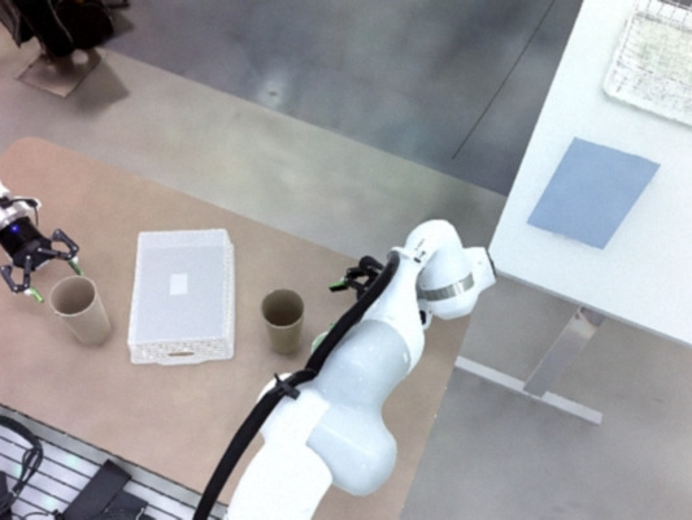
From the lens, the beige cup at [70, 297] is about 140 cm away.
The photo places the white plastic basket at [178, 267] at a depth of 147 cm.
Of the black block at [113, 481] and the spot at [401, 115], the one with the larger depth is the spot at [401, 115].
The photo places the spot at [313, 107] at a depth of 306 cm.
